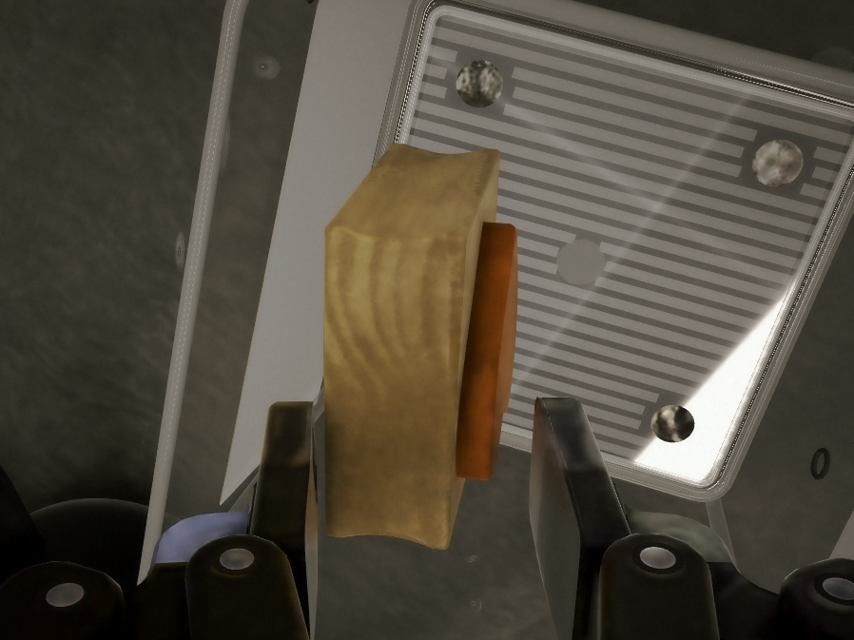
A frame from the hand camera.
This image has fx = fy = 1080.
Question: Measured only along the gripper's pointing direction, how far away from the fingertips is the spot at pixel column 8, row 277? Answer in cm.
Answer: 6.7 centimetres

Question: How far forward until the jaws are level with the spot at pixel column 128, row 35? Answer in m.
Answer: 0.061 metres

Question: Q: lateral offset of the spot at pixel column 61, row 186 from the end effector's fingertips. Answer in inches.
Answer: 2.8 inches to the left

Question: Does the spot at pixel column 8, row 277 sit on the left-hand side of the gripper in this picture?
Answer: Yes

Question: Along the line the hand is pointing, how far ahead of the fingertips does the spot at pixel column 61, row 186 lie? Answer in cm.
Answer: 6.4 centimetres

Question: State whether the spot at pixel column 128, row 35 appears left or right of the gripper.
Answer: Left

